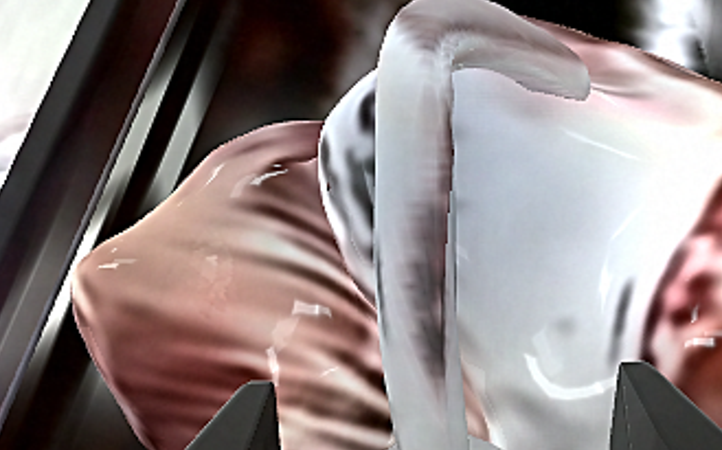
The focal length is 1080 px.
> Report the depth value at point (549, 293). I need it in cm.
15.9 centimeters.
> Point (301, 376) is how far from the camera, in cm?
19.2 centimeters.
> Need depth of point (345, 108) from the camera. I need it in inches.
6.9 inches.
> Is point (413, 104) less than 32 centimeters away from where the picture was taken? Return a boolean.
True
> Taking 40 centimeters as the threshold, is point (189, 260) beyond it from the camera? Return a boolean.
False
